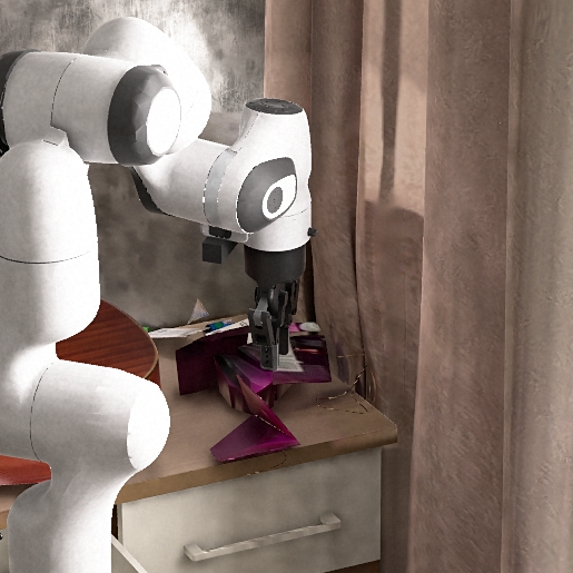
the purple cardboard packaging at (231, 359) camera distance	3.7 metres
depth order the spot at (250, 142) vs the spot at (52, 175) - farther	the spot at (250, 142)
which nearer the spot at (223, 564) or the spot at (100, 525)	the spot at (100, 525)
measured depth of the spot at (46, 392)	2.8 metres
